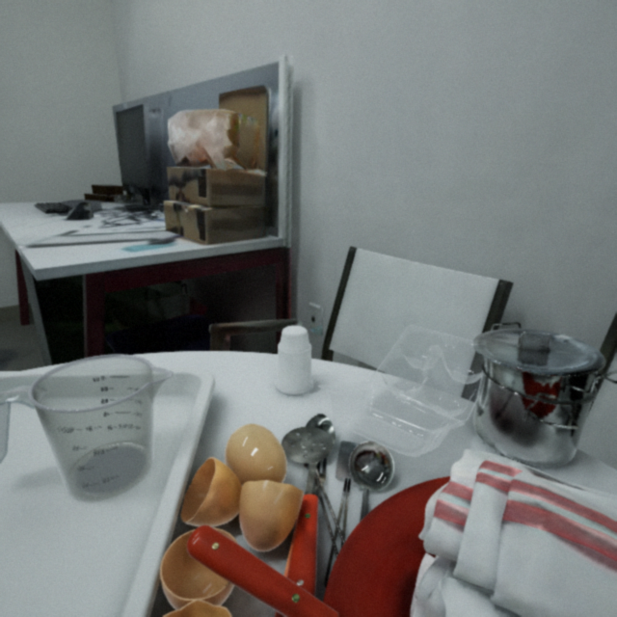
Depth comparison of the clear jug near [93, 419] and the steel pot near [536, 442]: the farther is the steel pot.
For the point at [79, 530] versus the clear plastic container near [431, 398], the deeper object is the clear plastic container near [431, 398].
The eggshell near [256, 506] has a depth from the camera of 10.1 inches.
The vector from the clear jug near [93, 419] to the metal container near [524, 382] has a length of 13.1 inches.
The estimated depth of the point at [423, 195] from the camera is 39.6 inches.
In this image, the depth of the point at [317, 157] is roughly 50.1 inches.
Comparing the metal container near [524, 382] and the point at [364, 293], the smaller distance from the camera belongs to the metal container near [524, 382].
